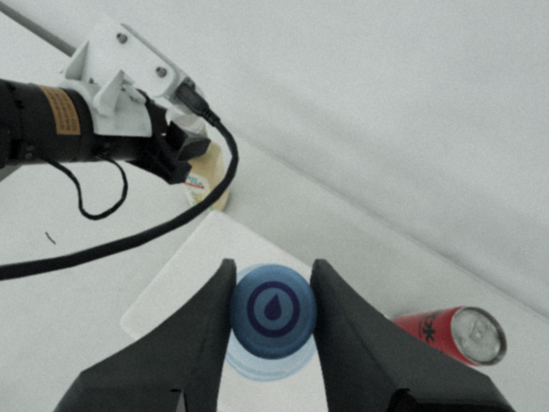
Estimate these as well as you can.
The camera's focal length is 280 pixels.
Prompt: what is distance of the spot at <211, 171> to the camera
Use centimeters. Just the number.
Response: 37

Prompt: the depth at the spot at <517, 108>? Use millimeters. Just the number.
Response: 244

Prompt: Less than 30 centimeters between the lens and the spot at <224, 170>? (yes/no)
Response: No

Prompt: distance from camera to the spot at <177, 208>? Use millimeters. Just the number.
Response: 478

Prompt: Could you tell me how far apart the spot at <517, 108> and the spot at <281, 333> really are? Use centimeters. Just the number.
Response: 29

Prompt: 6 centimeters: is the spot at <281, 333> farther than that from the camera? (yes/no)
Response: Yes

